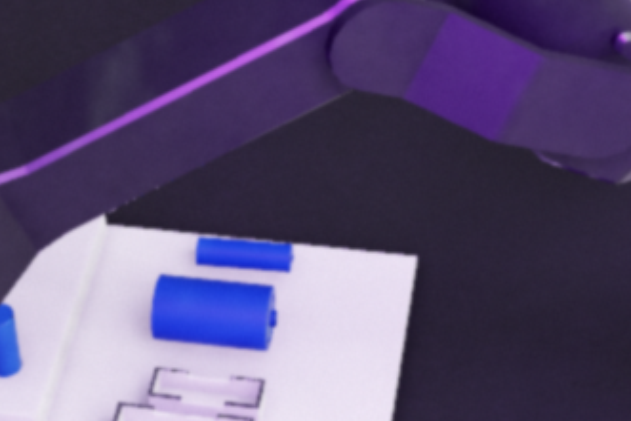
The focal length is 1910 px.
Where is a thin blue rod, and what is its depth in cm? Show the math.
Pixel: (279, 254)
Edges: (196, 250), (293, 258)
Size in the image = sqrt((293 - 196)^2 + (258 - 250)^2) = 97 px
Actual size: about 5.0 cm
Distance from the camera = focal length * actual size / size in the image = 1910 * 5.0 / 97 = 98.5 cm
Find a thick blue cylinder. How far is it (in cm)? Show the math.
Pixel: (214, 313)
Edges: (152, 306), (276, 319)
Size in the image = sqrt((276 - 152)^2 + (319 - 306)^2) = 125 px
Actual size: about 6.1 cm
Distance from the camera = focal length * actual size / size in the image = 1910 * 6.1 / 125 = 93.2 cm
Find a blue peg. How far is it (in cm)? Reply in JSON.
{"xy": [2, 351], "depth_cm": 92.4}
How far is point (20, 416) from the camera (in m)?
0.918
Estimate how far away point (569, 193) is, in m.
1.039
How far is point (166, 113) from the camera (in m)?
0.619
